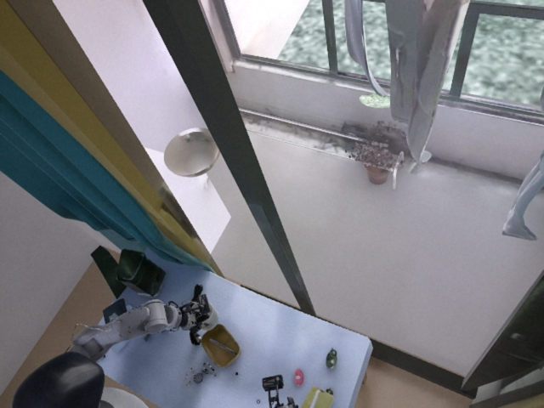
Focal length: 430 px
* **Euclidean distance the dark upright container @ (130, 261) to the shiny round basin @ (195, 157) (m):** 0.91
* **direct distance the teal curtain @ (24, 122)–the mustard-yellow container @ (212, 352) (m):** 1.18
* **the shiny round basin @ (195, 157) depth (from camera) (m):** 2.60
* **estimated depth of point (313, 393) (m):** 1.58
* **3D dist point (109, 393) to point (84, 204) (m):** 0.73
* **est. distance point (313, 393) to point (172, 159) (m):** 1.55
